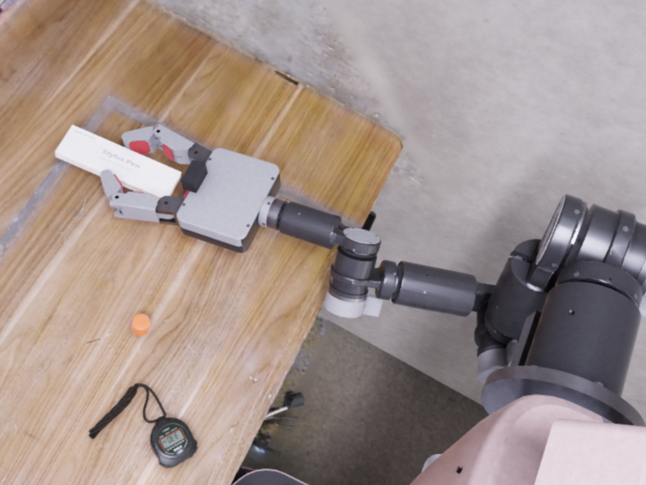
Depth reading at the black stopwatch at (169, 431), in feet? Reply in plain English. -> Somewhere near 3.8 ft.
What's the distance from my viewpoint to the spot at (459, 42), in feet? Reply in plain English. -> 4.1 ft or so.
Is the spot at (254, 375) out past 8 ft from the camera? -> No
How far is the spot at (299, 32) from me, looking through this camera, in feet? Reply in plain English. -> 4.6 ft or so.
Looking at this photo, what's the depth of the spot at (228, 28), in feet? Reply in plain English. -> Roughly 4.8 ft from the viewpoint.
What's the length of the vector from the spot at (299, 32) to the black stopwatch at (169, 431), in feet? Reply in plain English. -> They're about 2.3 ft apart.
